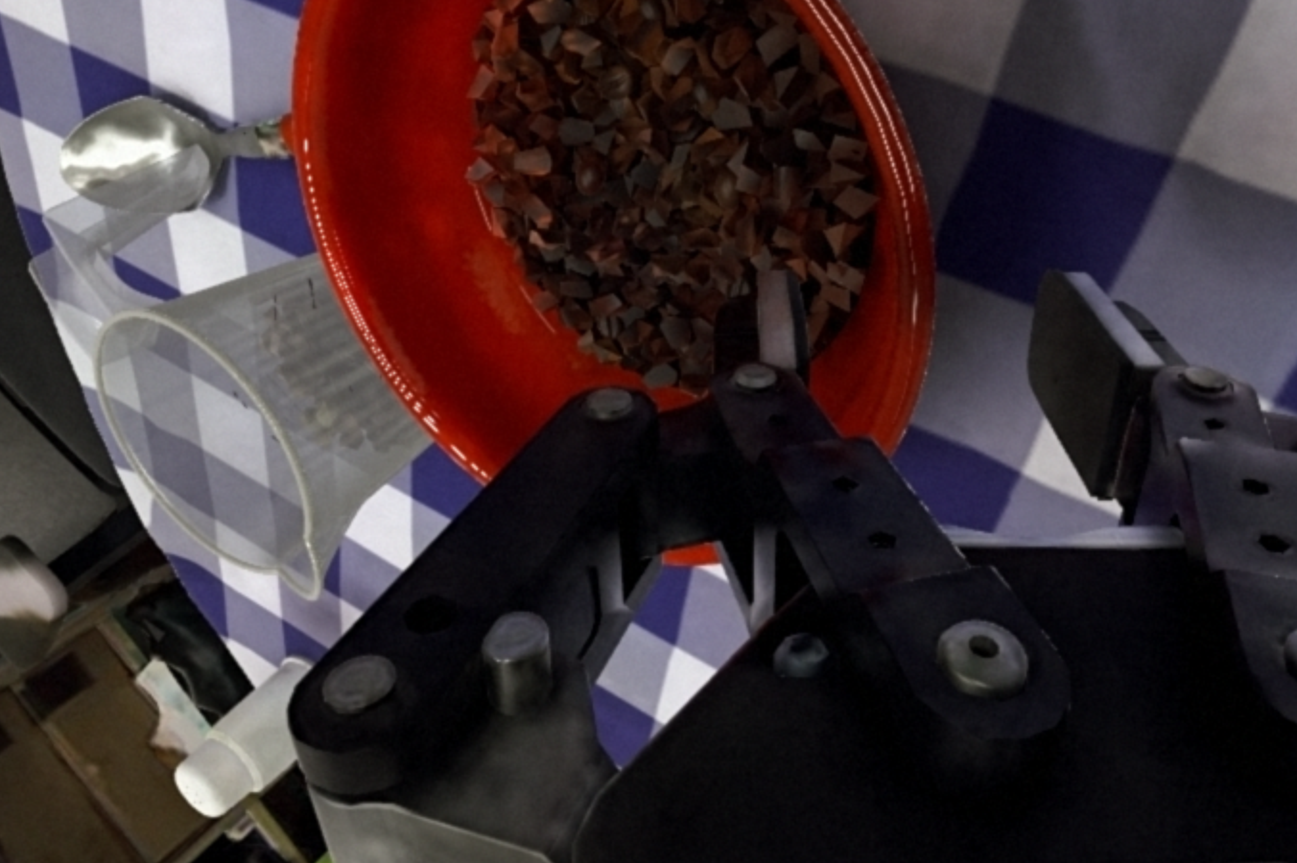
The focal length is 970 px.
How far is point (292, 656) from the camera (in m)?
0.491
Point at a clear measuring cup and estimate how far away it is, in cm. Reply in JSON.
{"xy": [242, 426], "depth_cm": 31.5}
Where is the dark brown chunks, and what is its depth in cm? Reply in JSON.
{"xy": [779, 68], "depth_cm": 21.7}
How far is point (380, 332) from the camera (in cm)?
25.8
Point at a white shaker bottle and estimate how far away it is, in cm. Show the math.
Position in the image: (250, 735)
Endpoints: (230, 709), (285, 768)
Size in pixels = √((285 − 230)² + (768 − 709)²) = 81 px
True size ≈ 3.9 cm
Depth = focal length × true size / size in pixels = 970 × 3.9 / 81 = 46.7 cm
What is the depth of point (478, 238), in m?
0.274
